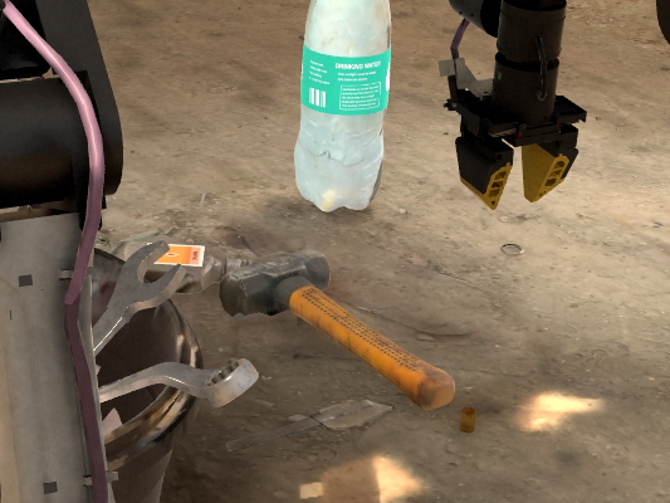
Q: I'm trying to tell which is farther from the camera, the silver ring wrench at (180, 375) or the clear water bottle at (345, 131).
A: clear water bottle
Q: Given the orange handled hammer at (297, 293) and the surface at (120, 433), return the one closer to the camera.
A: surface at (120, 433)
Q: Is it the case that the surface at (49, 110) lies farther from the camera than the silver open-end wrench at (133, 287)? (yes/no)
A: no
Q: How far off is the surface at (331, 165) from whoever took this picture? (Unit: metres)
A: 1.66
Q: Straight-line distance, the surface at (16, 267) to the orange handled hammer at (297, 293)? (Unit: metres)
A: 0.64
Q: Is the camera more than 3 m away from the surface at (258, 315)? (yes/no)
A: no
